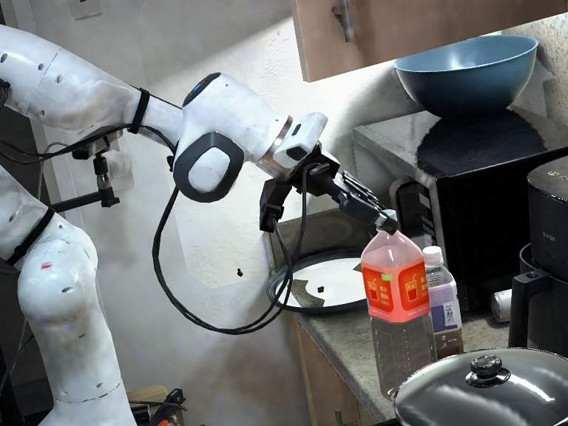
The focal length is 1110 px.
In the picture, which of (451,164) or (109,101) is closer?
(109,101)

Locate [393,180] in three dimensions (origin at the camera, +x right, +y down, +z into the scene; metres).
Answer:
(0.211, -0.064, 2.151)

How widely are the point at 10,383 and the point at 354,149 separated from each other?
857 mm

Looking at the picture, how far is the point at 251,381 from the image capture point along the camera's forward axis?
2518mm

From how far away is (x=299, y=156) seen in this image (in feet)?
5.09

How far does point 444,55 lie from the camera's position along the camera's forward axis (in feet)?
7.92

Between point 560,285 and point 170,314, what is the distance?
96.7 cm

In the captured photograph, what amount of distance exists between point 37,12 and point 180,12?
0.927 ft

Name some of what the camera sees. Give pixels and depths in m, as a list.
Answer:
- large plastic bottle (405, 317): 1.646 m

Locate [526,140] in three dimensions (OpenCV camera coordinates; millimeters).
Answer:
(448, -135, 2063)

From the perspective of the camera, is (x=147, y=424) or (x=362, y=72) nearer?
(x=147, y=424)

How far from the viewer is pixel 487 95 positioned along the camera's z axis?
2179 mm

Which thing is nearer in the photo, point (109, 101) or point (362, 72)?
point (109, 101)

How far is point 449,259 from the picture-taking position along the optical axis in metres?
1.98

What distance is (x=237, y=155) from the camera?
156.5cm

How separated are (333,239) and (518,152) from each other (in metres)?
0.57

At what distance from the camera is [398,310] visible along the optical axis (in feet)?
5.39

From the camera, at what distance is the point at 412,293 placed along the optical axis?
1645 mm
